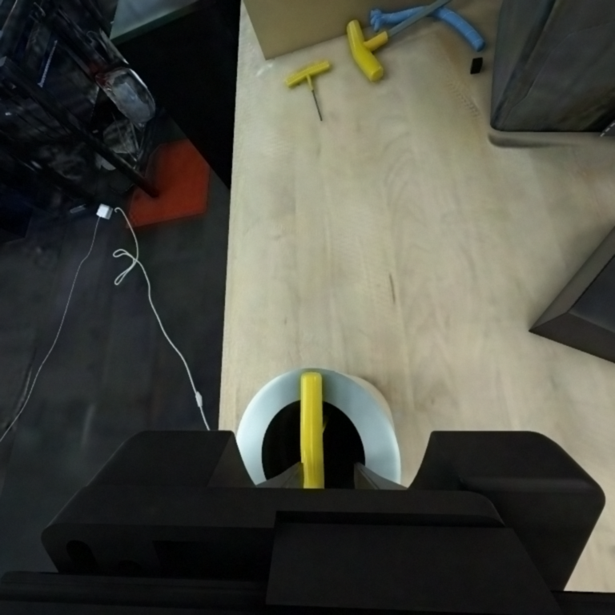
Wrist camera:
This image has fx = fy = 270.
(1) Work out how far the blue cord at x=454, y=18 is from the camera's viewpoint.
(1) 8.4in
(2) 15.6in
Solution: (2)
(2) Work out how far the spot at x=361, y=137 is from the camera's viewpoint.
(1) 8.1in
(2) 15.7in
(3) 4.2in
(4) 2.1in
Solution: (2)
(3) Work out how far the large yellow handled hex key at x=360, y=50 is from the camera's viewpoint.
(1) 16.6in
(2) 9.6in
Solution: (1)
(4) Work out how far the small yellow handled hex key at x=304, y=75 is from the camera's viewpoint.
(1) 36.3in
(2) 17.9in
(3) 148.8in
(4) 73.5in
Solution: (2)
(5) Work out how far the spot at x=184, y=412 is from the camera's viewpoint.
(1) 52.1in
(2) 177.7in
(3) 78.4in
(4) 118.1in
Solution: (1)
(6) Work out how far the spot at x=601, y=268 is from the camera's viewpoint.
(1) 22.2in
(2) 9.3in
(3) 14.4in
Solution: (2)
